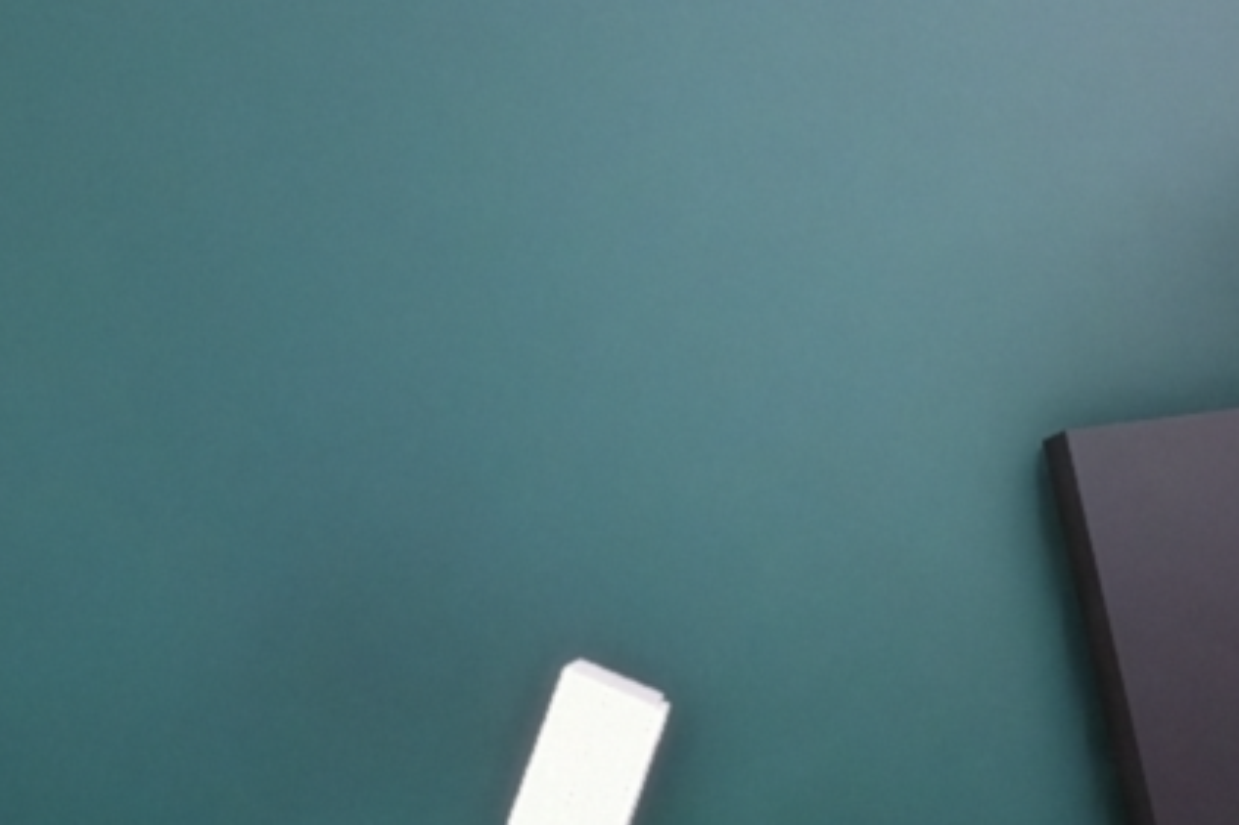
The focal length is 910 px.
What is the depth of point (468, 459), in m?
0.204
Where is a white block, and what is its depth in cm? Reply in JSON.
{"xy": [606, 770], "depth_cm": 17.0}
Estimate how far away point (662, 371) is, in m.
0.199
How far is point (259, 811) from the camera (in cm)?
19.8
